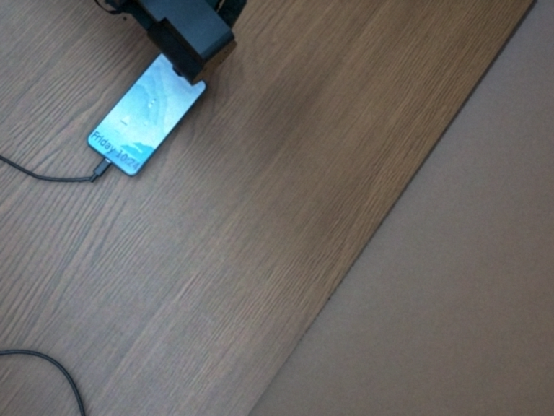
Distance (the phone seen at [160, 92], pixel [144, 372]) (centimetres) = 34.7
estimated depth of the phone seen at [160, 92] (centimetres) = 80.5
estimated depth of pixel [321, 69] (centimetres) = 86.6
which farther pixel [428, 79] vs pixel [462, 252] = pixel [428, 79]
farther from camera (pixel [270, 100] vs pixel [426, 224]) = pixel [270, 100]
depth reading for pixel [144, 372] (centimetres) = 76.0
